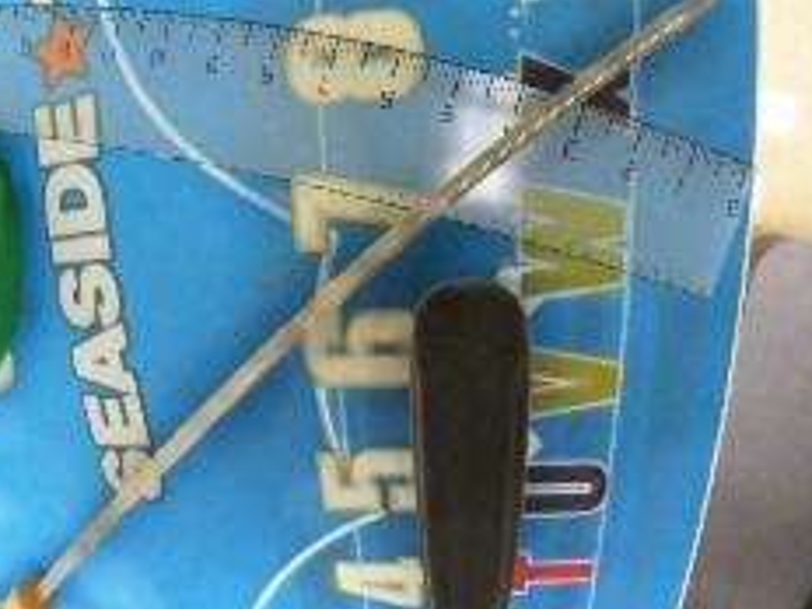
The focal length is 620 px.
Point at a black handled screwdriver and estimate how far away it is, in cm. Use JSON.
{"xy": [470, 425], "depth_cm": 9.3}
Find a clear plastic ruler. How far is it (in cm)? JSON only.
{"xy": [92, 64], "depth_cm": 8.4}
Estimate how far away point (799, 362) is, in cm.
35.9
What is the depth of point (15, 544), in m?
0.13
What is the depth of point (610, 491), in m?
0.12
